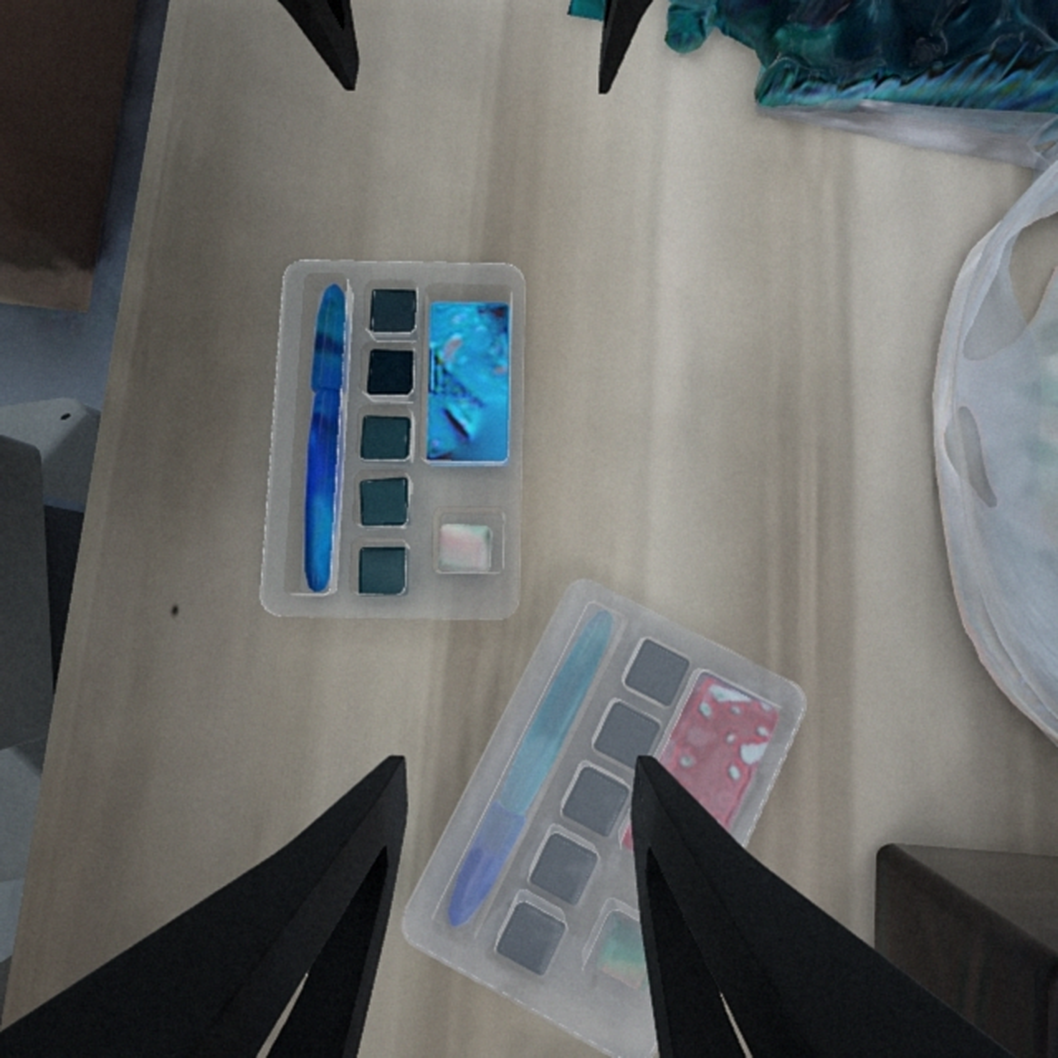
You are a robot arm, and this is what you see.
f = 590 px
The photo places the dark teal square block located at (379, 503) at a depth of 10 inches.
